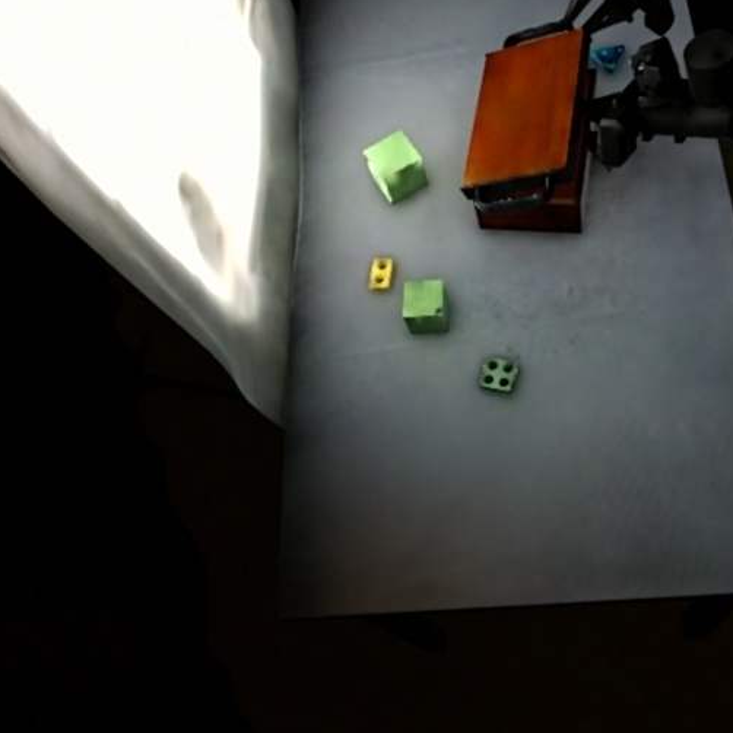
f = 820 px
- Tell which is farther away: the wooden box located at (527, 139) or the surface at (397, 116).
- The surface at (397, 116)
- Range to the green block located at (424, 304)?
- 40.3 inches
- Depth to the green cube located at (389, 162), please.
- 44.1 inches
